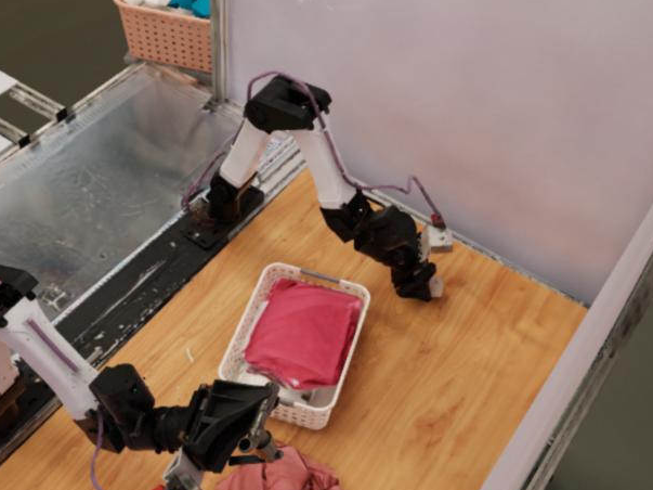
### The spot at (73,359) is how far from the camera?
Options: 6 feet | 4 feet
4 feet

### Judge whether the dark grey water faucet located at (262,439) lies more than 2 feet away from the camera.
Options: No | Yes
Yes

### What's the range from the camera to the spot at (391,75)?
Options: 4 feet | 6 feet | 3 feet
6 feet

### In three-dimensional space, how far apart are the crimson cloth located at (320,321) and the pink basket located at (129,10)?
Options: 3 feet | 2 feet | 5 feet | 1 foot
3 feet

### What's the distance to the white plastic basket located at (318,420) from the camera position?
Options: 1 foot | 2 feet | 3 feet | 5 feet
5 feet

### the depth at the spot at (261,175)?
Options: 6 feet | 13 feet | 27 feet
6 feet

### depth check: the spot at (123,202) beyond the crimson cloth located at (320,321)?
Options: Yes | No
Yes

